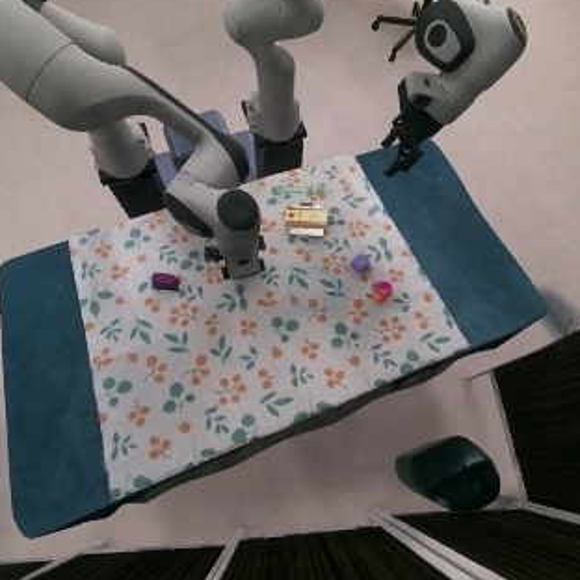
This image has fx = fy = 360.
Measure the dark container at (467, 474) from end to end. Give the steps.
True size ≈ 32.7 cm
Edge pixels: (410, 490), (493, 462)
Size in pixels = √((493 - 410)² + (490 - 462)²) = 88 px
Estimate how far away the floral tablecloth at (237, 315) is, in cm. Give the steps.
True size ≈ 91.0 cm
Edge pixels: (91, 377), (406, 245)
Size in pixels = √((406 - 91)² + (377 - 245)²) = 342 px
Distance from the camera = focal length · true size / size in pixels = 360 · 91.0 / 342 = 95.8 cm
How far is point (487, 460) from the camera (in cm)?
118.7
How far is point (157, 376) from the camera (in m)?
0.874
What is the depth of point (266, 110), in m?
1.086
